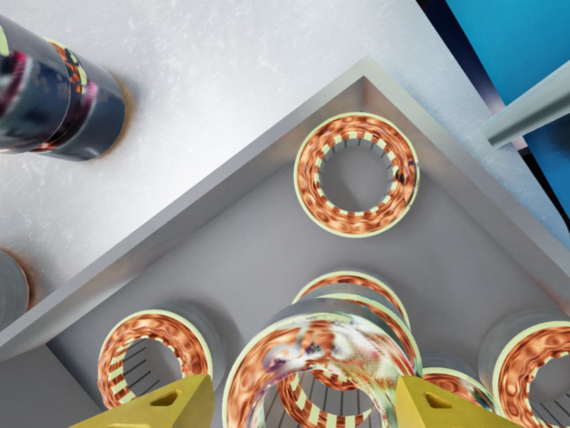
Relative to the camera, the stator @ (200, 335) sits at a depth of 33 cm.
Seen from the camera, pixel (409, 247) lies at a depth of 33 cm.
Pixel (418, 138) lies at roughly 27 cm from the camera.
